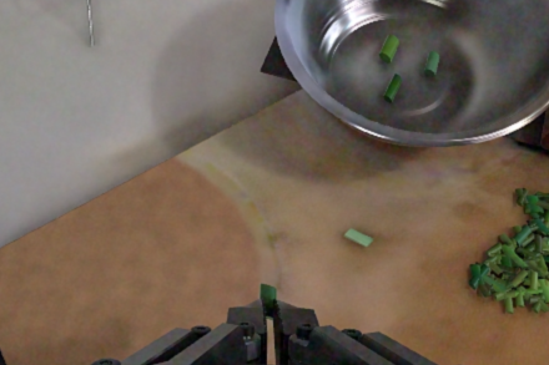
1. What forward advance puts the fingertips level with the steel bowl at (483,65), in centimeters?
14.8 centimeters
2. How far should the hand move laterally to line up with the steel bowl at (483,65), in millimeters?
141 millimeters right
